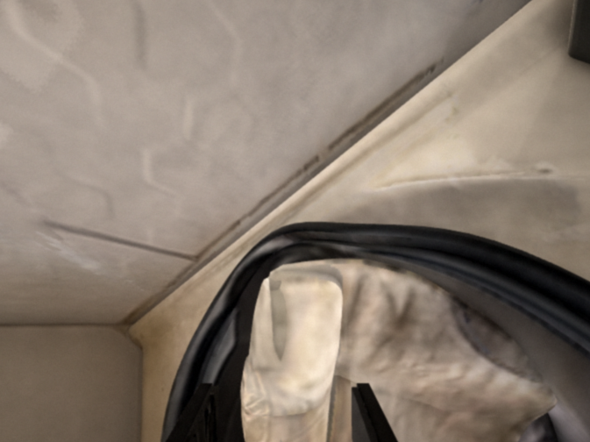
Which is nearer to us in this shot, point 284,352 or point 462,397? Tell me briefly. Going with point 284,352.
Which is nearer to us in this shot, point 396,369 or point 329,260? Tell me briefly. Going with point 329,260.
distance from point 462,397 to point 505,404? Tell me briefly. That's roughly 0.022 m.
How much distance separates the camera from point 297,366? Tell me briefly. 0.134 m.
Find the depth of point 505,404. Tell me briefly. Looks like 0.147 m.
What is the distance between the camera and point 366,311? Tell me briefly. Roughly 0.145 m.
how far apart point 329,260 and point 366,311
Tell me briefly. The distance is about 0.039 m.
